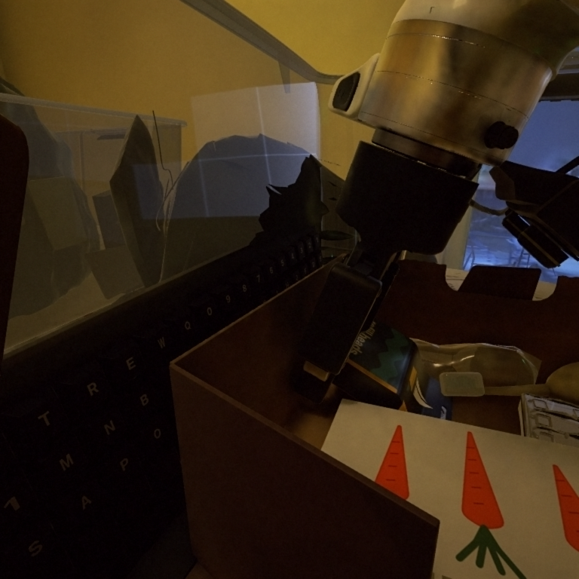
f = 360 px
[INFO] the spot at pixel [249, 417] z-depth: 10.7 cm
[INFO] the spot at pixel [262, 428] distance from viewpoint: 10.4 cm
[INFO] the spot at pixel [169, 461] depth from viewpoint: 17.6 cm
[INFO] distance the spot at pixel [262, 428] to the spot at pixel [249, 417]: 0.6 cm
